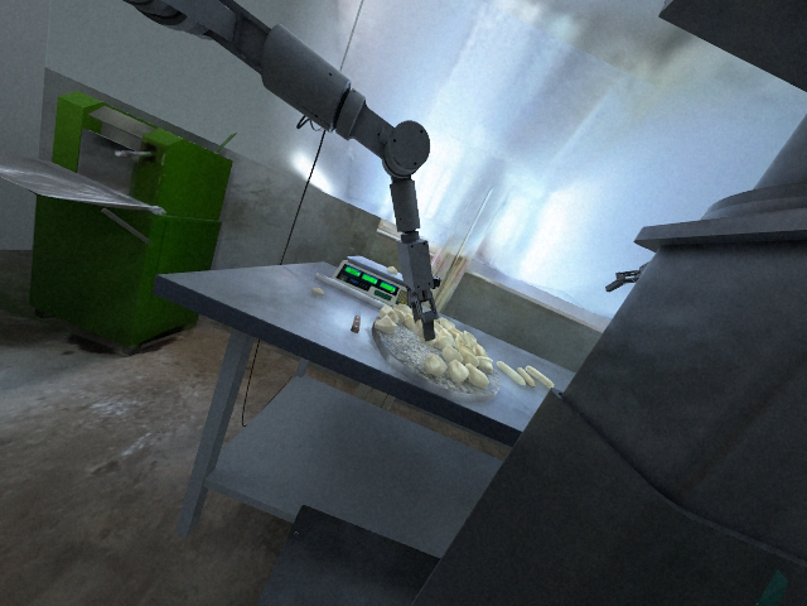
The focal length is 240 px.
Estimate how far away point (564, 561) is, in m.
0.184
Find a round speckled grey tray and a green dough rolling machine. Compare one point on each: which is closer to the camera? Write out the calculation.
Round speckled grey tray: at (402, 342), depth ≈ 59.4 cm
Green dough rolling machine: at (110, 166), depth ≈ 106.1 cm
Comparison: 59.4 < 106.1
Answer: round speckled grey tray
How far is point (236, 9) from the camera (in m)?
0.280
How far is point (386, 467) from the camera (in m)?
0.977
